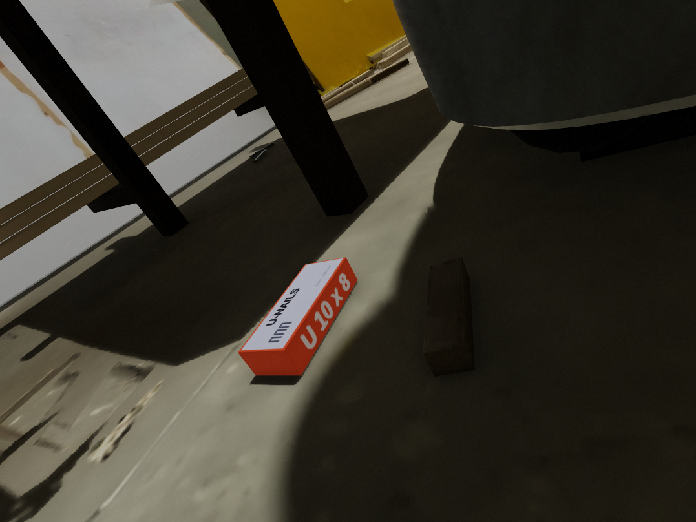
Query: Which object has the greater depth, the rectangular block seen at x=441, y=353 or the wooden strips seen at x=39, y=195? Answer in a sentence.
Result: I'd go with the wooden strips.
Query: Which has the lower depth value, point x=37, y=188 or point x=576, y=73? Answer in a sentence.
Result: That's point x=576, y=73.
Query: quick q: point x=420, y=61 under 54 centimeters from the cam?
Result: Yep
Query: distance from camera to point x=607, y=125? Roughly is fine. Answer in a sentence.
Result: The camera is 32 centimeters from point x=607, y=125.
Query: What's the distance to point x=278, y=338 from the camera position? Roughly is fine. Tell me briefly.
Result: About 29 centimeters.
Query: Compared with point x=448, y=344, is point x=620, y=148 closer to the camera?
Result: Nope
